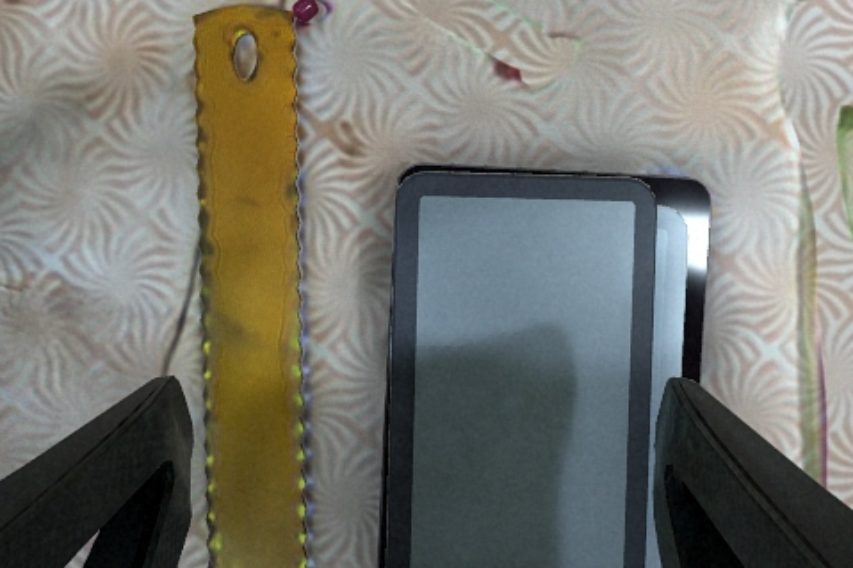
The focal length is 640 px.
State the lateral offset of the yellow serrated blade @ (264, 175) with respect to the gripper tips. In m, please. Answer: Just about 0.039 m to the left.
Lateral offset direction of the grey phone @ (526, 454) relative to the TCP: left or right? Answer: It's right for the grey phone @ (526, 454).
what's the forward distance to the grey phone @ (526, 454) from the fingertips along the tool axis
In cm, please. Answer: Around 1.8 cm forward.
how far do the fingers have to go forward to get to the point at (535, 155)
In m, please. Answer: 0.070 m ahead.
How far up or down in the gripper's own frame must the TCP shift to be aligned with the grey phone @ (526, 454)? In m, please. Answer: It's 0.032 m down.
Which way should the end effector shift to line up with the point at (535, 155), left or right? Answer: My answer: right.
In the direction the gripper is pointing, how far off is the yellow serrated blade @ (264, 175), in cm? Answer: About 6.5 cm.
